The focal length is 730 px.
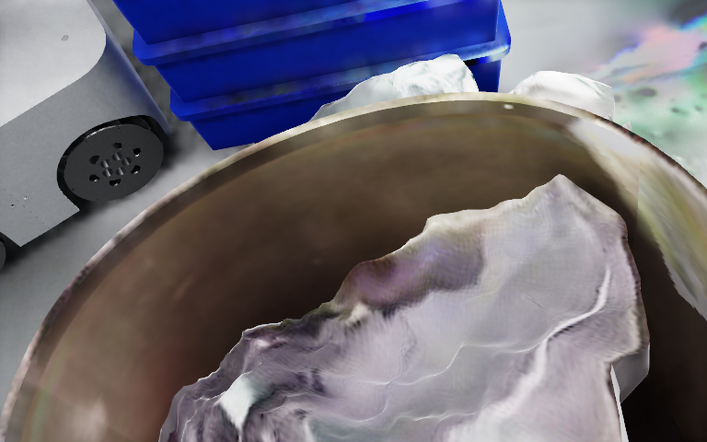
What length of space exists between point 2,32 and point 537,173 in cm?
101.7

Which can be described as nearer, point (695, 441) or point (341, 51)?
point (695, 441)

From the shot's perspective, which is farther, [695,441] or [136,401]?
[695,441]

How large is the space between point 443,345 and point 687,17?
1.075 m

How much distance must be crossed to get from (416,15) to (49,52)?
24.36 inches

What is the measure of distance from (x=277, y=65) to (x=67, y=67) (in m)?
0.345

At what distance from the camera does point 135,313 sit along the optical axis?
67.8 cm

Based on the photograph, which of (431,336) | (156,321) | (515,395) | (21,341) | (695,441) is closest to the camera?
(515,395)

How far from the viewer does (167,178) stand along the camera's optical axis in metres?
1.450

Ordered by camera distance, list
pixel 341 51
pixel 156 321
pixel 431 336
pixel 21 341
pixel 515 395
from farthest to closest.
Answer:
pixel 21 341
pixel 341 51
pixel 156 321
pixel 431 336
pixel 515 395

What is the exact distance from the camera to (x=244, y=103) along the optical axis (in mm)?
1307

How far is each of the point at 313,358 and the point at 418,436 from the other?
157mm

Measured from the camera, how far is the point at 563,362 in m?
0.517

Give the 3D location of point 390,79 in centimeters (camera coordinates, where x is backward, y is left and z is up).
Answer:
(-118.9, -6.1, 23.1)

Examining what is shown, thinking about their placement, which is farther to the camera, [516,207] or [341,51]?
[341,51]

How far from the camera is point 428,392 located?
584mm

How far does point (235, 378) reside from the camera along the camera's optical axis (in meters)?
0.671

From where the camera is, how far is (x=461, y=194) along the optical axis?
2.496 feet

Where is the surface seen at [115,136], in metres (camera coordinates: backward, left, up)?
(-1.308, 0.428, 0.151)

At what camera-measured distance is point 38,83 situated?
119.5cm

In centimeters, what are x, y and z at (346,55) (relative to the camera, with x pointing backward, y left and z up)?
(-125.5, 1.2, 28.5)

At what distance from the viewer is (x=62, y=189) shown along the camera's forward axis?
58.61 inches

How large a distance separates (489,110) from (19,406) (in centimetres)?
45.0
